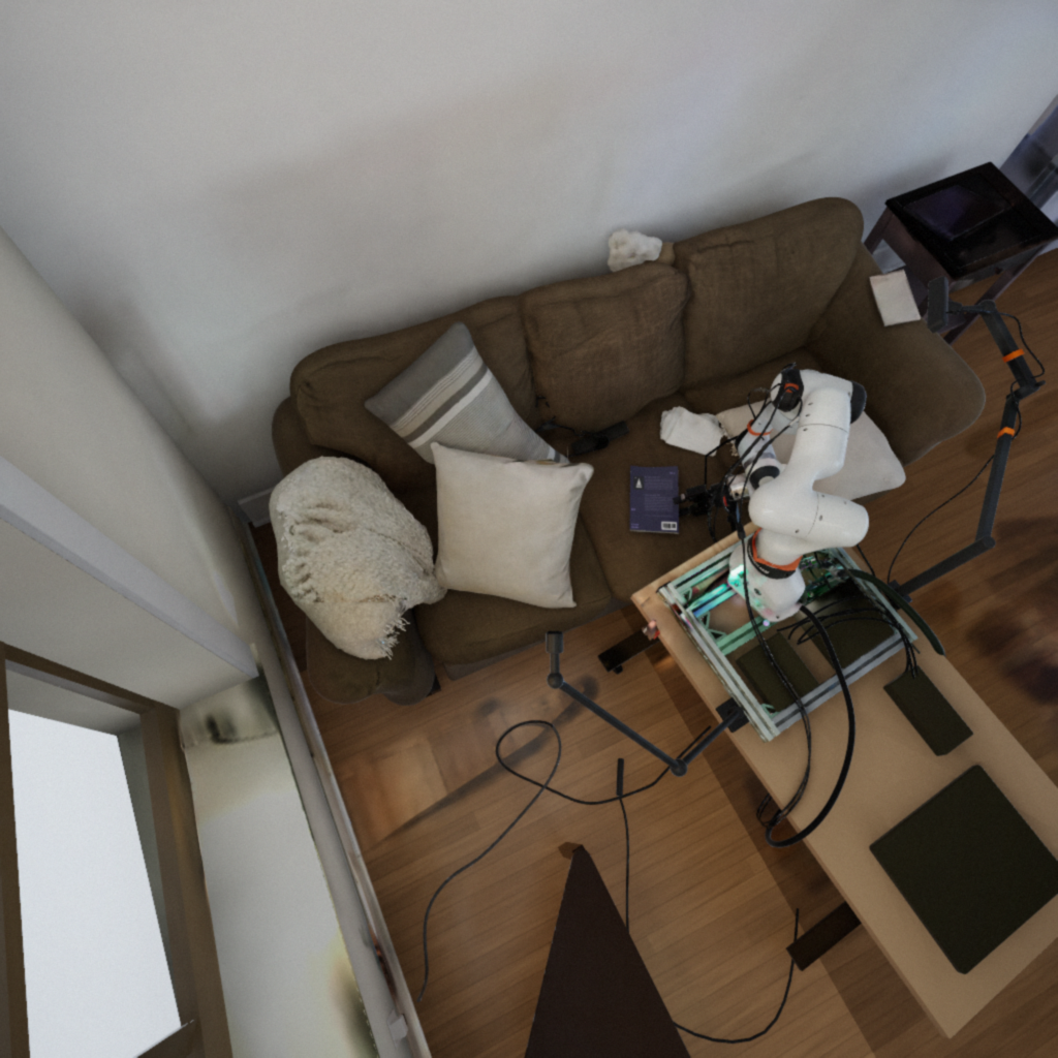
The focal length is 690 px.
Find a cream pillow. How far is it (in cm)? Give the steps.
Position in the image: (529, 529)
Endpoints: (494, 595), (512, 458)
Apparent size = √((512 - 494)² + (595 - 458)²) = 138 px
Actual size ≈ 39.6 cm
Distance from the camera = focal length × actual size / apparent size = 690 × 39.6 / 138 = 198.0 cm
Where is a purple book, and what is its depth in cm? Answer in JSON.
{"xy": [656, 504], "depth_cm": 221.5}
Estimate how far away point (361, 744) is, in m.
2.354
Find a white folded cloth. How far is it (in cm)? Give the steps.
Position in the image: (684, 423)
Endpoints: (661, 420), (721, 438)
Apparent size = √((721 - 661)² + (438 - 420)²) = 63 px
Actual size ≈ 20.8 cm
Distance from the camera = focal length × actual size / apparent size = 690 × 20.8 / 63 = 227.8 cm
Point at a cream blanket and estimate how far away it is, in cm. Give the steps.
Position in the image: (353, 579)
Endpoints: (283, 479), (403, 613)
Apparent size = √((403 - 283)² + (613 - 479)²) = 180 px
Actual size ≈ 48.9 cm
Distance from the camera = focal length × actual size / apparent size = 690 × 48.9 / 180 = 187.4 cm
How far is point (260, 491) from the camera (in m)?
2.508
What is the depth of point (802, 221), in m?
2.204
